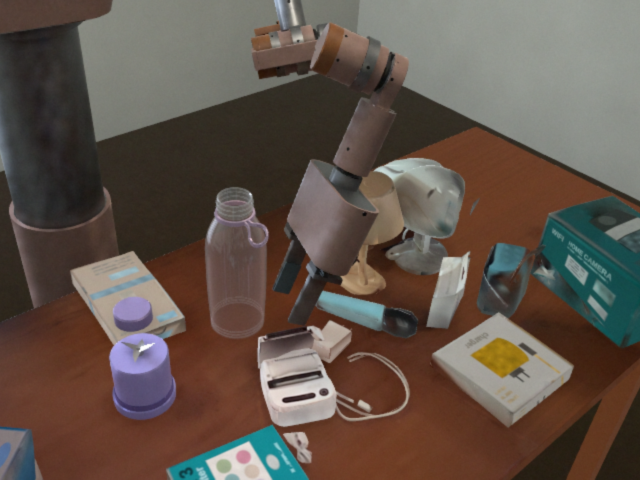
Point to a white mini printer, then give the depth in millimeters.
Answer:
(296, 396), 838 millimeters

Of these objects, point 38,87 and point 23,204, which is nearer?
point 38,87

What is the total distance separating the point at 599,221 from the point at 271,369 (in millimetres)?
533

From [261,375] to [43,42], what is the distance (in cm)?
59.9

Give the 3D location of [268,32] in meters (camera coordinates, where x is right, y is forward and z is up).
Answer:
(-0.078, 1.055, 0.314)

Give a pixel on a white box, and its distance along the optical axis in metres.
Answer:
(517, 358), 0.919 metres

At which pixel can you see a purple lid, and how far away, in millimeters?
(138, 310), 933 millimeters

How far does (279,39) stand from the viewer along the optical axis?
1026 mm

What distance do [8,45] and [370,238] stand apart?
603mm

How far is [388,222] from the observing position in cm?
96.1

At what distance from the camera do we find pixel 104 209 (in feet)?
4.220

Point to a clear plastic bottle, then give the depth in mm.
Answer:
(233,271), 884 mm

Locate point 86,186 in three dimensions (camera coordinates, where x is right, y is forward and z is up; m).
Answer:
(-0.408, 1.225, 0.093)

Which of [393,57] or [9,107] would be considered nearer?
[393,57]

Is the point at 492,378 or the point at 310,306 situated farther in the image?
the point at 492,378

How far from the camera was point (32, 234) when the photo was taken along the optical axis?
1.232 meters

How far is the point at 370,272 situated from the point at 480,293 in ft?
0.569

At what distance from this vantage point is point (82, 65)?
114.0cm

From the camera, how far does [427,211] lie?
3.261ft

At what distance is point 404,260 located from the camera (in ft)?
3.607

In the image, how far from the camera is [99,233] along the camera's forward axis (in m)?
1.282
